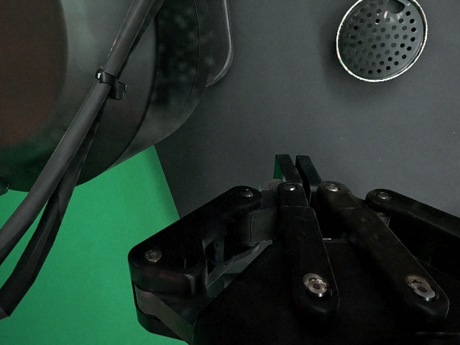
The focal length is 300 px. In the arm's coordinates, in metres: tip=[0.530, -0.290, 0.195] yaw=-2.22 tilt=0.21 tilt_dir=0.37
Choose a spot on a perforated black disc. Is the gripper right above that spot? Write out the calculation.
Perforated black disc: pixel (419, 38)
Where the gripper would land: (289, 111)
Gap right in the image: about 0.127 m
Gap up in the image: about 0.085 m
Image right, in the arm's axes = (cos(yaw), sin(yaw)) = (cos(-2.22), sin(-2.22)) = (-0.605, -0.797)
Image up, in the arm's axes = (-sin(yaw), cos(yaw)) = (0.797, -0.605)
Move = gap right * image right + gap up * image up = 0.127 * (-0.605, -0.797) + 0.085 * (0.797, -0.605) = (-0.009, -0.153) m
Goal = tip + move = (0.530, -0.290) + (-0.009, -0.153) = (0.521, -0.443) m
Distance to move = sqrt((-0.009)^2 + (-0.153)^2) = 0.153 m
Lined up (within 0.02 m)? 0.153 >= 0.02, so no
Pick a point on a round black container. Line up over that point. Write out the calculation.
Round black container: pixel (414, 1)
Where the gripper would land: (289, 111)
Gap right in the image: about 0.115 m
Gap up in the image: about 0.118 m
Image right, in the arm's axes = (cos(yaw), sin(yaw)) = (cos(-2.22), sin(-2.22)) = (-0.605, -0.797)
Image up, in the arm's axes = (-sin(yaw), cos(yaw)) = (0.797, -0.605)
Move = gap right * image right + gap up * image up = 0.115 * (-0.605, -0.797) + 0.118 * (0.797, -0.605) = (0.024, -0.163) m
Goal = tip + move = (0.530, -0.290) + (0.024, -0.163) = (0.554, -0.453) m
Distance to move = sqrt(0.024^2 + (-0.163)^2) = 0.165 m
Lined up already (within 0.02 m)? 0.165 >= 0.02, so no
